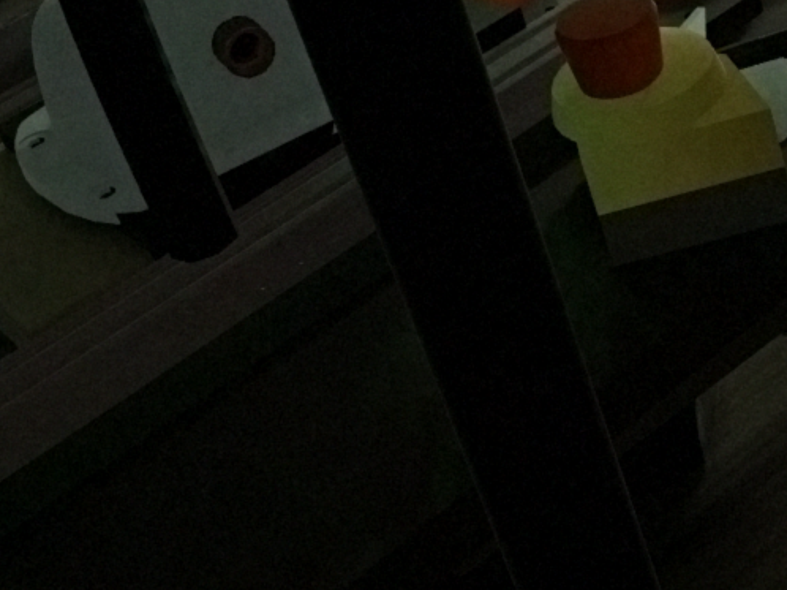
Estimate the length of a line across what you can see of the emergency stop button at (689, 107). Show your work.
Actual size ≈ 7.5 cm
Endpoints: (570, 139), (756, 90)
Size in the image = sqrt((756 - 570)^2 + (139 - 90)^2) = 192 px
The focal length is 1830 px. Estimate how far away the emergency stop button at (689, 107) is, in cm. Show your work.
Distance from the camera = focal length * actual size / size in the image = 1830 * 7.5 / 192 = 71.5 cm
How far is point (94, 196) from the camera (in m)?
0.79
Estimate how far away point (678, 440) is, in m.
1.75
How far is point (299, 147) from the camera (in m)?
0.79
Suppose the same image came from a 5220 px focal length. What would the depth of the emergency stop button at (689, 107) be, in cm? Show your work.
Distance from the camera = focal length * actual size / size in the image = 5220 * 7.5 / 192 = 203.9 cm
